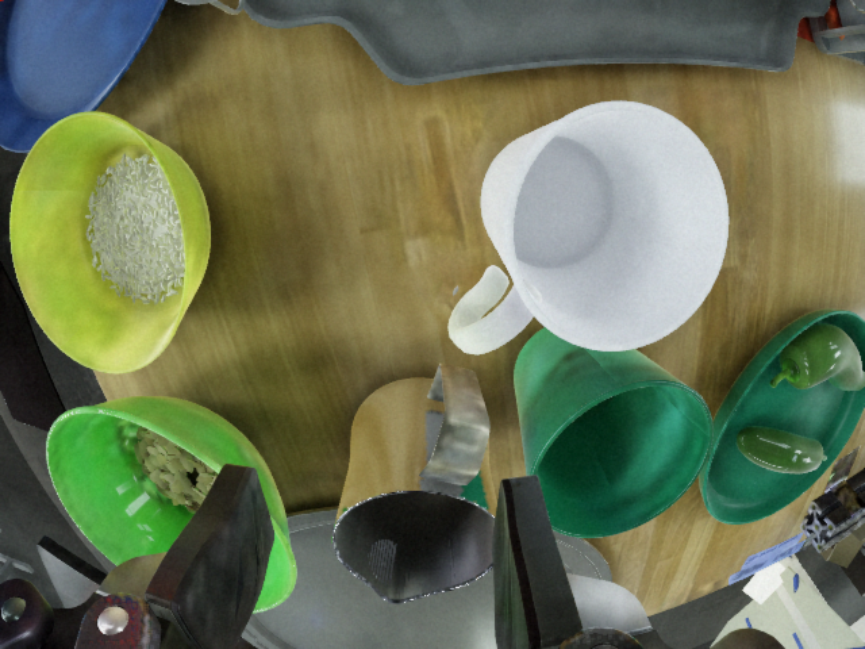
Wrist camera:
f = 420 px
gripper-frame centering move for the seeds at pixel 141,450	17.2 centimeters to the left and 7.9 centimeters down.
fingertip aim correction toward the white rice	13.3 centimeters to the left and 6.7 centimeters up.
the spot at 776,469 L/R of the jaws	Right.
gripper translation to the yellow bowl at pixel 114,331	15.5 centimeters to the left, 0.4 centimeters up and 10.1 centimeters forward.
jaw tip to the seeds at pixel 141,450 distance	22.0 centimeters.
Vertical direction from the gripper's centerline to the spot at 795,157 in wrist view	Up.
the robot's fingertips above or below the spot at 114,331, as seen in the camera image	Below.
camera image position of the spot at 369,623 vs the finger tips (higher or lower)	Lower.
